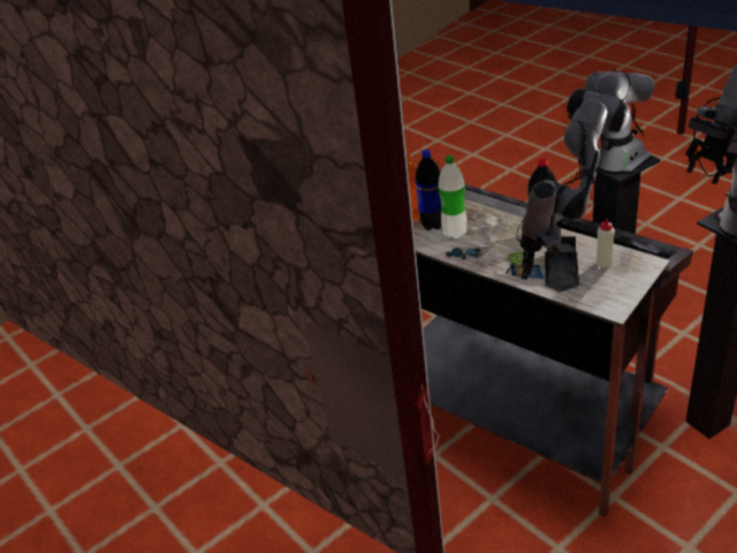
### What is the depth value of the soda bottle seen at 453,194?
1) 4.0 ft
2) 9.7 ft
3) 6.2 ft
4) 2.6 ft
2) 9.7 ft

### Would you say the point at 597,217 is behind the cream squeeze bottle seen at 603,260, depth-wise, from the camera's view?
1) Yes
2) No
1) Yes

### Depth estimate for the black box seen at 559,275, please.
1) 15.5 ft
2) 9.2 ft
2) 9.2 ft

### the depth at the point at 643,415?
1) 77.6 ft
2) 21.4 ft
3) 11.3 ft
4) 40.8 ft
3) 11.3 ft

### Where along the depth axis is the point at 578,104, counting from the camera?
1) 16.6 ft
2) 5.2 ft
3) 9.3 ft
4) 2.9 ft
3) 9.3 ft

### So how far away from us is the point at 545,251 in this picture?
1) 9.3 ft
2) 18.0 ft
1) 9.3 ft

